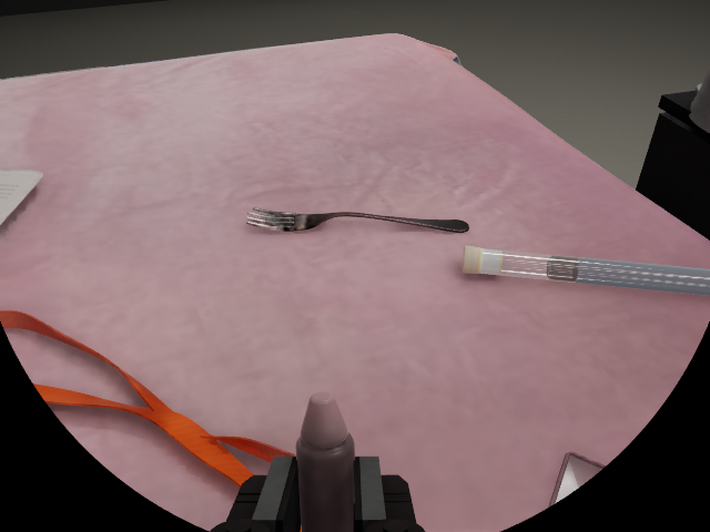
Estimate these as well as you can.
For the fingertips to be even with the fork located at <315, 220>, the arm must advance 38.5 centimeters.
The approach depth from the fingertips to the tube located at <514, 267> is about 31.9 centimeters.
To center on the fork located at <315, 220>, the arm must translate left.
Aiming the tool tip at the tube located at <514, 267> without moving forward requires 12.6 centimeters to the right and 2.7 centimeters up.
For the fingers to line up with the orange lanyard located at <206, 449>, the hand should shift 7.5 centimeters to the left.
